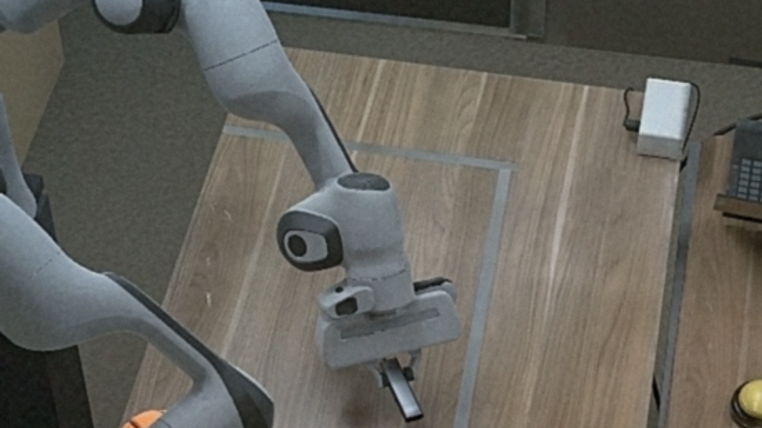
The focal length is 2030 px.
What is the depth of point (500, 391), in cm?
293.4
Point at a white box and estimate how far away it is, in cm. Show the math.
Position in the image: (664, 133)
Edges: (641, 116), (686, 122)
Apparent size = √((686 - 641)² + (122 - 116)²) = 45 px
Real size ≈ 7.1 cm
Distance from the camera = focal length · real size / apparent size = 2030 · 7.1 / 45 = 320.3 cm
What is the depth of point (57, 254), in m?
2.22
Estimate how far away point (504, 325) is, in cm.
301.6
